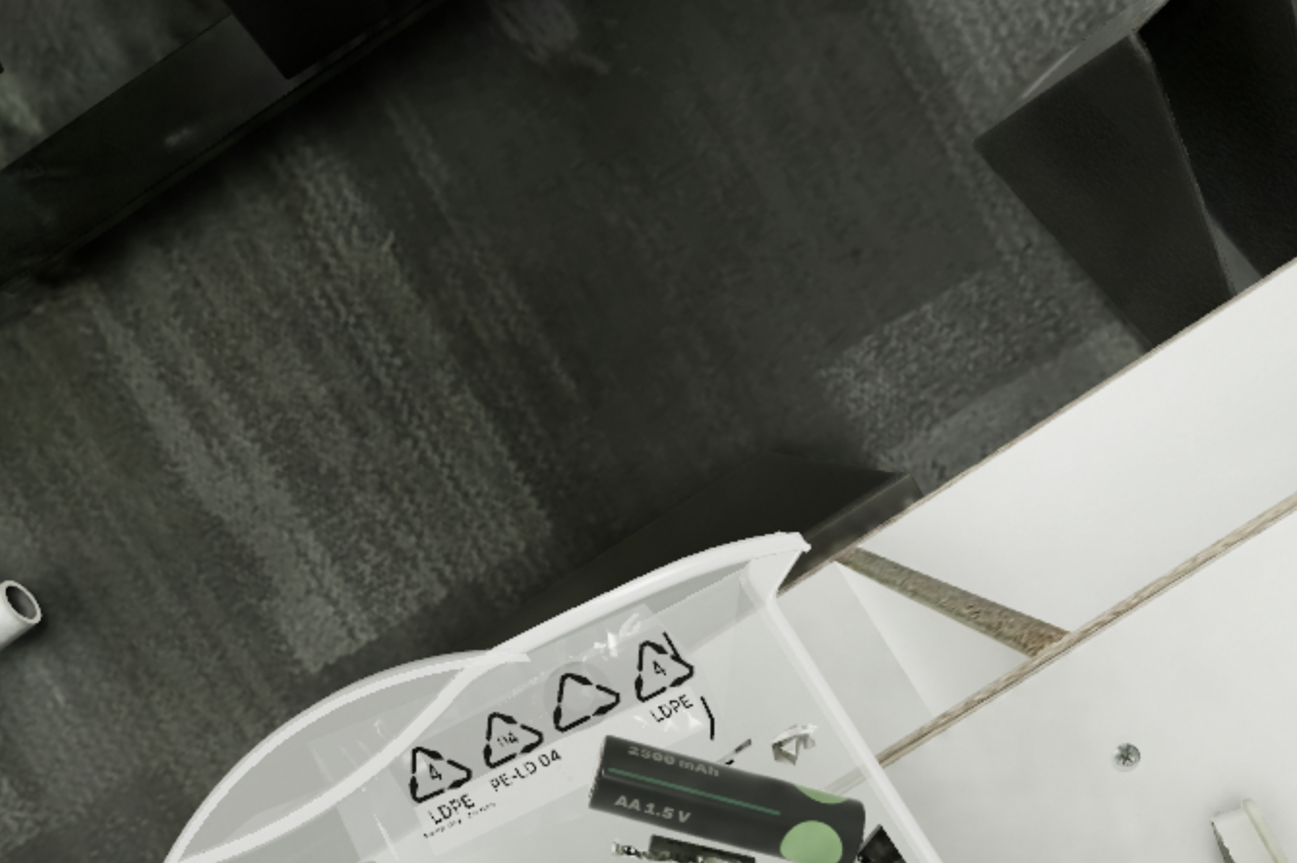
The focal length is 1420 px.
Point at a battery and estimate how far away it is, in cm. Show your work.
Location: (746, 825)
Endpoints: (592, 770), (863, 840)
Size in the image = √((863 − 592)² + (840 − 770)²) = 280 px
Physical size ≈ 5.0 cm
Depth = focal length × physical size ÷ size in the image = 1420 × 5.0 ÷ 280 = 25.4 cm
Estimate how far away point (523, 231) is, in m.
1.12
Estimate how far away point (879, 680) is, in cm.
68.4
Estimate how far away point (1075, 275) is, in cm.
112.8
